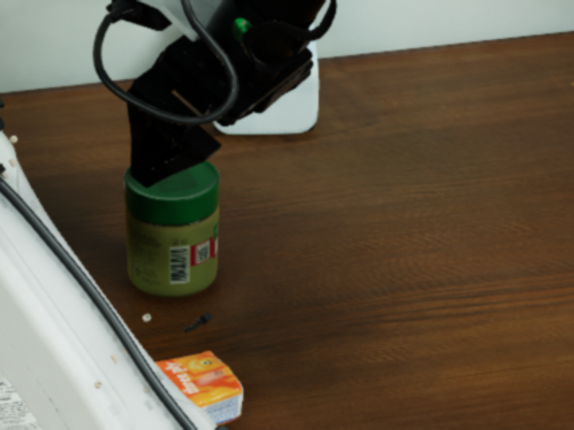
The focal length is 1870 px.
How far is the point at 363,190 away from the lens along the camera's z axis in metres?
1.467

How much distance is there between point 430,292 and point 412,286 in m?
0.015

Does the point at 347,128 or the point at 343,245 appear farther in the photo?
the point at 347,128

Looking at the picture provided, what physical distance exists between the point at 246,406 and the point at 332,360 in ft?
0.257

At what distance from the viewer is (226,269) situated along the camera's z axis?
4.474 feet

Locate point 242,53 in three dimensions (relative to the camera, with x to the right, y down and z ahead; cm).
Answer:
(-2.8, -10.4, 119.4)

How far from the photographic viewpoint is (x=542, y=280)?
1.362 m

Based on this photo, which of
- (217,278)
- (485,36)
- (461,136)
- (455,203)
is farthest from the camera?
(485,36)

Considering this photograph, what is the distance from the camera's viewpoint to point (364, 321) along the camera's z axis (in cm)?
131.0

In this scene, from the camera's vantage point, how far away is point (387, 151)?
152.3cm

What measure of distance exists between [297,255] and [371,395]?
0.178 metres

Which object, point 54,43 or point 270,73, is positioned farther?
point 54,43

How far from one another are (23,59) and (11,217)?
72.0 cm

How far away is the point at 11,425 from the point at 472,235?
0.419 metres

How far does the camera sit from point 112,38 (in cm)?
159.8

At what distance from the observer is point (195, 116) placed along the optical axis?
47.38 inches

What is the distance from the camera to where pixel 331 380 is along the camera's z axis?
1.249m

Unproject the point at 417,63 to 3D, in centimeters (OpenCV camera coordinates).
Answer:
(11.6, -13.5, 166.2)

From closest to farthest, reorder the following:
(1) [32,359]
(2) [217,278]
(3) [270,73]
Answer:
1. (1) [32,359]
2. (3) [270,73]
3. (2) [217,278]

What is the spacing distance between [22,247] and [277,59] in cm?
36.2

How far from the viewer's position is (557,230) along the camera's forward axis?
142.2 centimetres

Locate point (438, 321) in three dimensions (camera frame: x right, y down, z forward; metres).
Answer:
(0.107, 0.075, 1.312)
